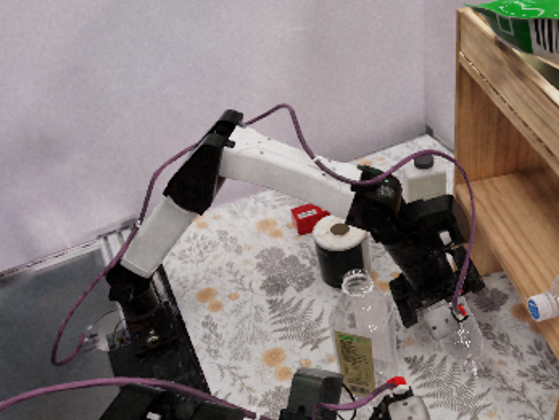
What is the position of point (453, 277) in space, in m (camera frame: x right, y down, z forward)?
(0.254, 0.099, 0.836)

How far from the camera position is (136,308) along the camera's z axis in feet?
3.46

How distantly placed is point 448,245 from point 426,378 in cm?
25.1

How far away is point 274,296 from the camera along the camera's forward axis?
109.5cm

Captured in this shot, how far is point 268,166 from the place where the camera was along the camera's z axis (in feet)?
2.59

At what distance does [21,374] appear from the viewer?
1065 mm

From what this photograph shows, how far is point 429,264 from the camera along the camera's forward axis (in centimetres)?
82.6

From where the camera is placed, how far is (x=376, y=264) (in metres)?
1.11

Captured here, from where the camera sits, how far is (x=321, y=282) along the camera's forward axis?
1103 mm

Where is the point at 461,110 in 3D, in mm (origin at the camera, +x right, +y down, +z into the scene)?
(262, -144, 840)

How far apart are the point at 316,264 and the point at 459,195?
344 millimetres

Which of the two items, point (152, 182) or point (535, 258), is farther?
point (152, 182)

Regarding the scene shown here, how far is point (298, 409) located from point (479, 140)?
485 mm

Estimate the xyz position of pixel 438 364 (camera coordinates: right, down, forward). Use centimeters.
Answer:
(25.2, 24.6, 90.1)

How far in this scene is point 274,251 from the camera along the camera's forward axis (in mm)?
1199

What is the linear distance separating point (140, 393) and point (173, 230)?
488 mm

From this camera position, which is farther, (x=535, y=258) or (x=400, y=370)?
(x=400, y=370)

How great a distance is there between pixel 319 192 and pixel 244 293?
39.3 centimetres

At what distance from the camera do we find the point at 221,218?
4.341 feet

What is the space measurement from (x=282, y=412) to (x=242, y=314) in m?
0.42
